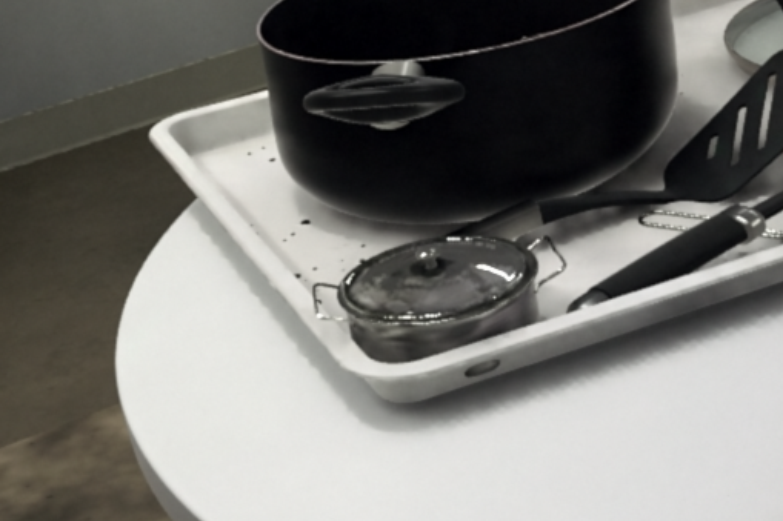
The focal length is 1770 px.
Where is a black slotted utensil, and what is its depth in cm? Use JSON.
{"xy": [703, 180], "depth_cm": 98.4}
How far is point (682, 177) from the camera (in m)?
0.998
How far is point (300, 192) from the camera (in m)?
1.090
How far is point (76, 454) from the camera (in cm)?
235.1
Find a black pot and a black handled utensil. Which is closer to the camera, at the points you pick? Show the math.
Black pot: at (365, 49), depth ≈ 115.7 cm
Black handled utensil: at (709, 240), depth ≈ 87.2 cm
Comparison: 87.2 < 115.7
Answer: black handled utensil
